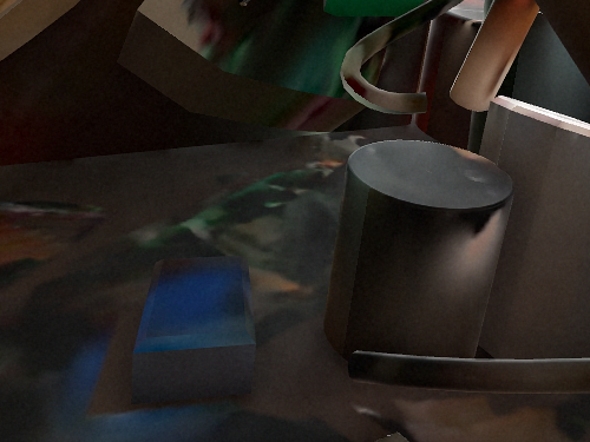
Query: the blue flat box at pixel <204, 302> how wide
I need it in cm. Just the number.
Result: 3.5
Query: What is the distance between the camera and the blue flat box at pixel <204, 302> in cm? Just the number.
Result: 27.0
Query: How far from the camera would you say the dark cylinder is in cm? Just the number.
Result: 25.2
